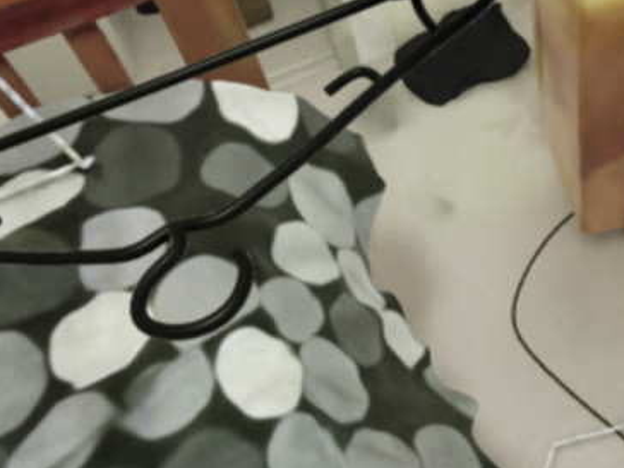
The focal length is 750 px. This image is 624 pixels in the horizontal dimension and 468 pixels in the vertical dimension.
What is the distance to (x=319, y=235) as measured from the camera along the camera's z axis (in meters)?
0.821

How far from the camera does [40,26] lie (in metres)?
0.786

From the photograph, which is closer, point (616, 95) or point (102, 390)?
point (102, 390)

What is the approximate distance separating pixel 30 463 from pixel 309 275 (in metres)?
0.300

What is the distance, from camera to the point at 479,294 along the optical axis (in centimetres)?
146.7

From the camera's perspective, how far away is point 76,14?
0.786m

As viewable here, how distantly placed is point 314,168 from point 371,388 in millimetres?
306

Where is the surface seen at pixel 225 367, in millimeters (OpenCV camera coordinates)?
(-70, 110, 625)

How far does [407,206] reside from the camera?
164.0cm

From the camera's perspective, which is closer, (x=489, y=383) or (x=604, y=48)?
(x=604, y=48)

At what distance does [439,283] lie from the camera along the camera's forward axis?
4.936ft

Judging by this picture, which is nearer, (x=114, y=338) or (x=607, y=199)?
(x=114, y=338)

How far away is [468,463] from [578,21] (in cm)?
66.0

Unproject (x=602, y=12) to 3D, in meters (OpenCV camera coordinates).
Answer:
(0.402, -0.307, 1.008)

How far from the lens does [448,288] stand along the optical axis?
1.492m

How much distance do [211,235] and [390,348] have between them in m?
0.220

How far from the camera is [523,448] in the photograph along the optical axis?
49.89 inches

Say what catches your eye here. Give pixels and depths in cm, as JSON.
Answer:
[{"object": "black clothes hanger", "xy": [151, 275], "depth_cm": 36.2}]
